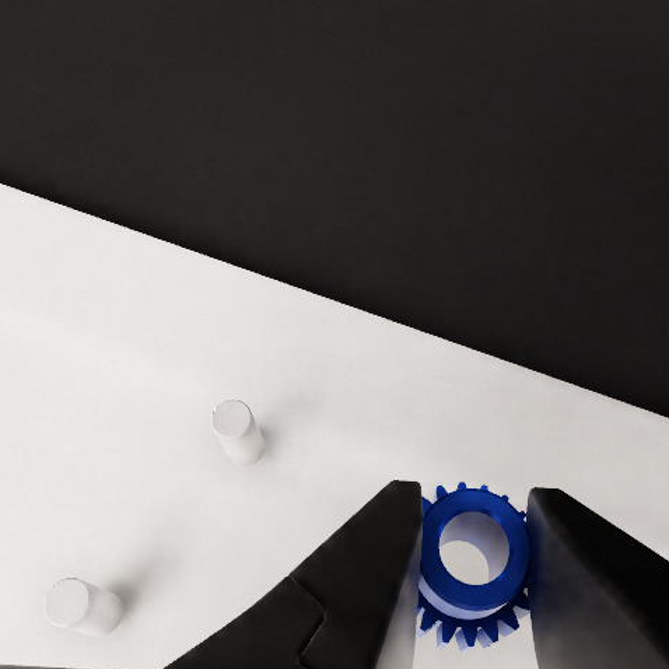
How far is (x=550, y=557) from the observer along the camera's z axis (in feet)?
0.29

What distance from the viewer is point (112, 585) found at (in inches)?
6.13

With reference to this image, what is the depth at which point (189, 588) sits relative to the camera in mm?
154

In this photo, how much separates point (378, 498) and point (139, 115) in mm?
152

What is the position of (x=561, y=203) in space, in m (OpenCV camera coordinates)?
(0.058, -0.034, 0.194)

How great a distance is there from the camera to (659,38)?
217mm

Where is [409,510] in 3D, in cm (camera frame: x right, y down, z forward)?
(0.9, 2.1, 9.3)

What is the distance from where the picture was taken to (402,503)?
0.10 meters

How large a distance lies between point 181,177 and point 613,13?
136mm

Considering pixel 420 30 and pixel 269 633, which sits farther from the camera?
pixel 420 30

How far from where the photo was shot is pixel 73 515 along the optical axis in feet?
0.53

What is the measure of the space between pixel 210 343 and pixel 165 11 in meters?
0.11

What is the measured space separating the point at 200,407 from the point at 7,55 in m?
0.13

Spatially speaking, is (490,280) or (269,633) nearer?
(269,633)

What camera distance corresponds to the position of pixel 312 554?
0.08 meters

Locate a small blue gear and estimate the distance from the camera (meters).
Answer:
(487, 619), 0.108 meters

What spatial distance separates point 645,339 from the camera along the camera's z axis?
177 mm

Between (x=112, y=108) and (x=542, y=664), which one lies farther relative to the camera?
(x=112, y=108)
